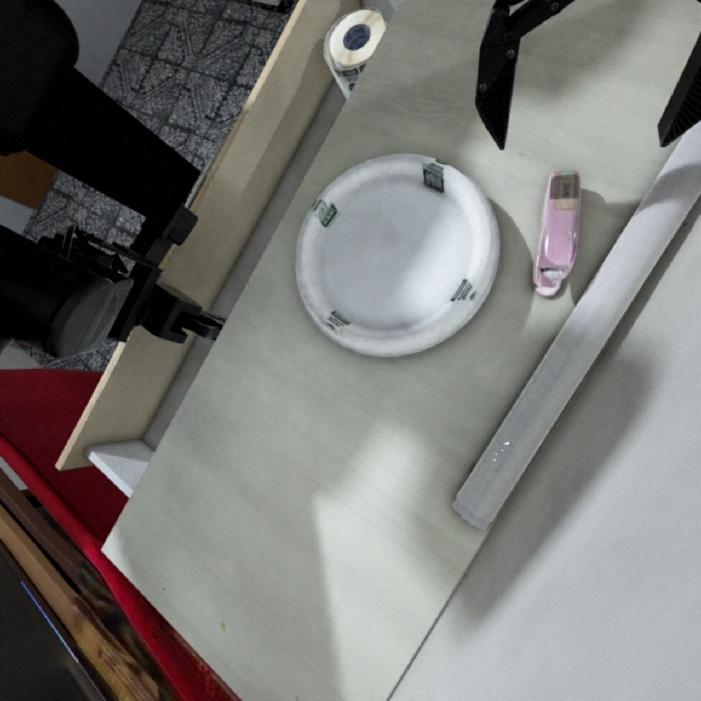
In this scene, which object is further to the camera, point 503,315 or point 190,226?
point 190,226

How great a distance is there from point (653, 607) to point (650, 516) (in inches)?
2.40

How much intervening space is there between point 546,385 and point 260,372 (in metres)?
0.301

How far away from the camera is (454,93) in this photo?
418 millimetres

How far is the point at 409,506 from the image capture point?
382mm

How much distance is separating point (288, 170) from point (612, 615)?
67.3 centimetres

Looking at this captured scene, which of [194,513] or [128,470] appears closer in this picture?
[194,513]

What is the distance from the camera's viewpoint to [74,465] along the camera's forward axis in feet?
1.903

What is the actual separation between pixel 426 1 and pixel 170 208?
378 millimetres

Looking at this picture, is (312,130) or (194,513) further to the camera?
(312,130)

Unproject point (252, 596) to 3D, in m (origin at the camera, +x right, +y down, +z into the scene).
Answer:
(-0.108, 0.271, 0.422)

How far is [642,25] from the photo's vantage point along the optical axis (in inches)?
14.47

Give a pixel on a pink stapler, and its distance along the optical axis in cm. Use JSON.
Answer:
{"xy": [556, 252], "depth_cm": 32.2}

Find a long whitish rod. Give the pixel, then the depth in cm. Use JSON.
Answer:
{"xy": [605, 304], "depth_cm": 31.9}

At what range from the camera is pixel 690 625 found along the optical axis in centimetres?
11.0

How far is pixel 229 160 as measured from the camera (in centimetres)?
54.3

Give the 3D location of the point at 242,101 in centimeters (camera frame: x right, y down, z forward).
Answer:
(-54.1, -124.9, 191.6)

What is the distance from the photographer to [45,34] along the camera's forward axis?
40.5 cm

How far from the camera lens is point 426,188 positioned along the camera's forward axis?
0.375 m
